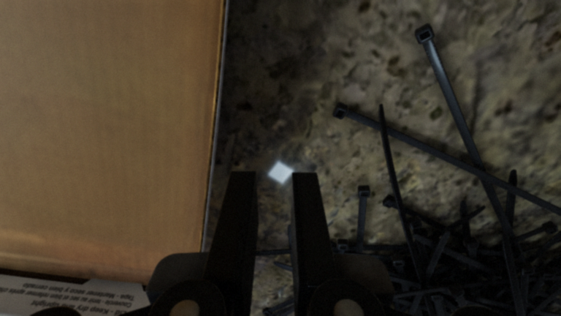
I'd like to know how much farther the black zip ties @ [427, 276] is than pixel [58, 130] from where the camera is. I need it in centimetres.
The black zip ties @ [427, 276] are more remote from the camera than pixel [58, 130] by 3.1 cm.

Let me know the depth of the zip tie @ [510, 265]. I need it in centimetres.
Along the camera's viewing axis, the zip tie @ [510, 265] is 17.9 cm out.

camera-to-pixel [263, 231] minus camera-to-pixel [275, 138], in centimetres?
Along the optical axis, pixel [263, 231] lies beyond pixel [275, 138] by 3.5 cm.

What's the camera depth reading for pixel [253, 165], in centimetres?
Relative to the camera, pixel [253, 165] sits at a depth of 17.6 cm.

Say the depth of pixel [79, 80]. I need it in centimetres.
The camera depth at pixel [79, 80] is 14.9 cm.

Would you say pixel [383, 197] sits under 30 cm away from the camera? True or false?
true

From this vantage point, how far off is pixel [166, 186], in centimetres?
From the lens, pixel [166, 186] is about 18.1 cm away.

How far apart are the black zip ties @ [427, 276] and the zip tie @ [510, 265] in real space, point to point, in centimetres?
Measured in 3D, the distance from the black zip ties @ [427, 276] to the zip tie @ [510, 265] is 4.9 cm.

